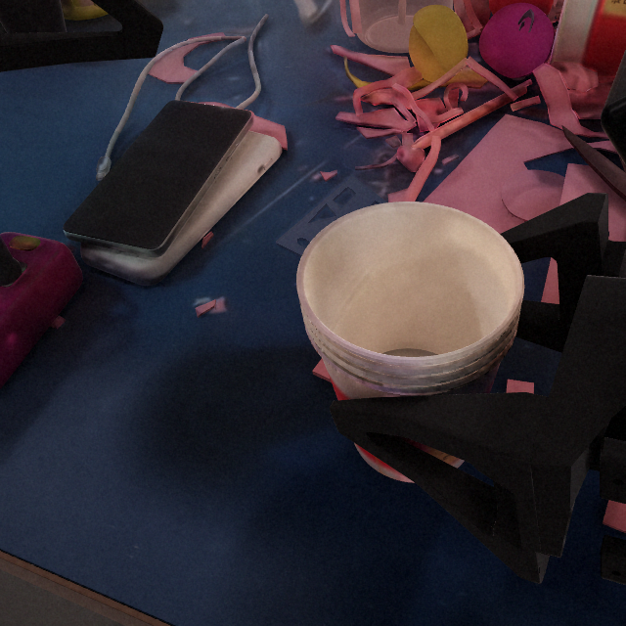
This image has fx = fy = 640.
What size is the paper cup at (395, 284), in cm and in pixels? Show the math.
Physical span ≈ 7.2 cm
Opposite edges: (296, 284), (524, 284)
Span in pixels = 524 − 296 = 228 px
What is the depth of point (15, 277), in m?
0.36
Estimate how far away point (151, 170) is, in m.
0.43
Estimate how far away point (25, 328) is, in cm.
35.4
